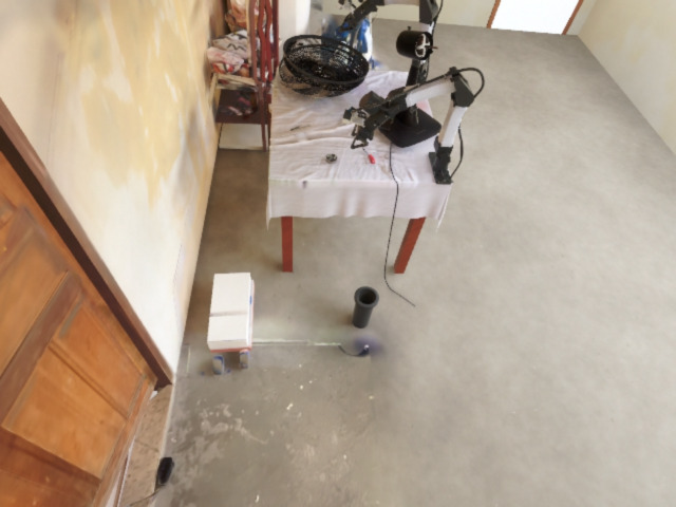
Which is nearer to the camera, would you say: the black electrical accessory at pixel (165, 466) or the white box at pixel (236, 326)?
black electrical accessory

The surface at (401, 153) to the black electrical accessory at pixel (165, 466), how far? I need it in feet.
5.5

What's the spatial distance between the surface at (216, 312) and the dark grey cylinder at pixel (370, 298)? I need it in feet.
2.5

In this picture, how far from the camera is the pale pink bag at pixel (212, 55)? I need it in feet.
8.4

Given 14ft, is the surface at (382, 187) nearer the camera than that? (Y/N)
Y.

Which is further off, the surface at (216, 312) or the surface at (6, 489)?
surface at (216, 312)

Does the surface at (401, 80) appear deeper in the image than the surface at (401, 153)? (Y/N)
Y.

